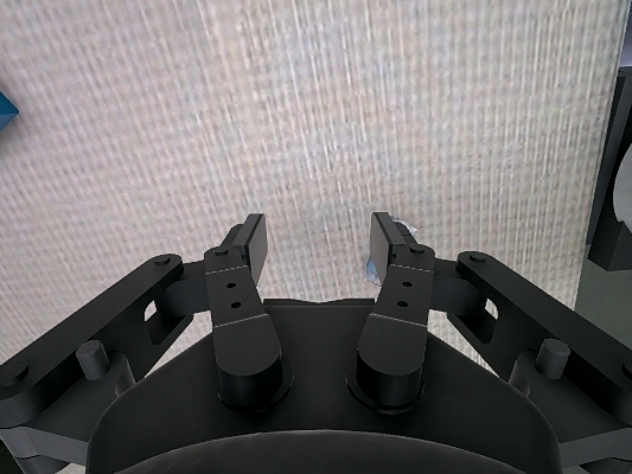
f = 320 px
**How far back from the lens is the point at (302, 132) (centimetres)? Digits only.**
25.5

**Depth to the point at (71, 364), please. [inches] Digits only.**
2.7

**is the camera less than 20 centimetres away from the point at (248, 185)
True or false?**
false

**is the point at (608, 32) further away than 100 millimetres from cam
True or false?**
true

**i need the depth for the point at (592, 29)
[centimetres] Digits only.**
22.5

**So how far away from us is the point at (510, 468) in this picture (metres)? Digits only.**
0.029

